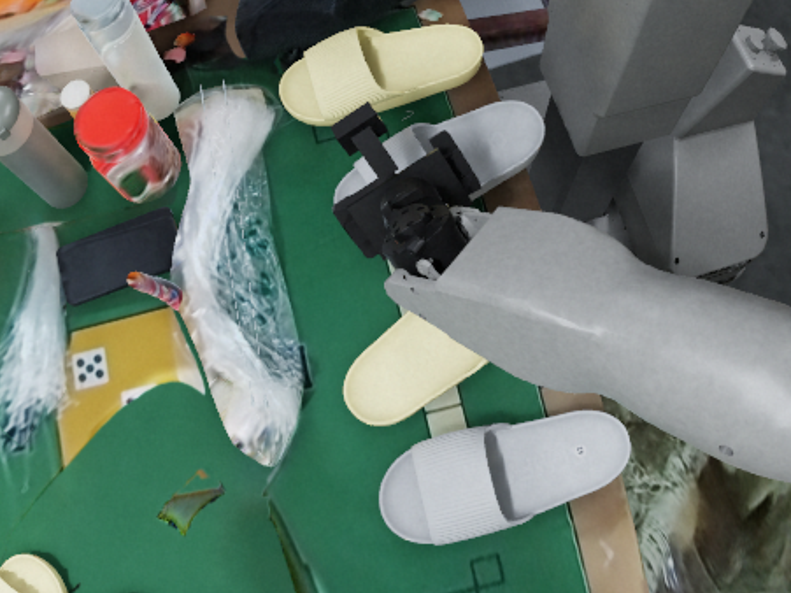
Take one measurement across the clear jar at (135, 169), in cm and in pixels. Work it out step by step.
Real span ~ 8.7 cm
Opposite edges: (114, 187), (170, 140)
Apparent span = sqrt((170 - 114)**2 + (187 - 140)**2) = 73 px
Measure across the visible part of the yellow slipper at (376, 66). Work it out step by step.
Real span ~ 25.8 cm
Opposite edges: (280, 96), (478, 35)
Apparent span = sqrt((478 - 280)**2 + (96 - 35)**2) = 207 px
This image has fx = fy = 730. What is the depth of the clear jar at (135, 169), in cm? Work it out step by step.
Distance from the camera = focal length * real span / apparent span = 730 * 8.7 / 73 = 87.0 cm
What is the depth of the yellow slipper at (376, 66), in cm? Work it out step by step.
Distance from the camera = focal length * real span / apparent span = 730 * 25.8 / 207 = 91.0 cm
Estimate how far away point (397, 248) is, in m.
0.54
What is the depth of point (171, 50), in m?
0.95
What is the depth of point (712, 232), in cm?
109.5
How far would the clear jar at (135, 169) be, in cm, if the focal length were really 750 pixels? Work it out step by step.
Distance from the camera = focal length * real span / apparent span = 750 * 8.7 / 73 = 89.4 cm
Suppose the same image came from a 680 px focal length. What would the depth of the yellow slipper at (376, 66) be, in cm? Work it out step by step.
Distance from the camera = focal length * real span / apparent span = 680 * 25.8 / 207 = 84.8 cm
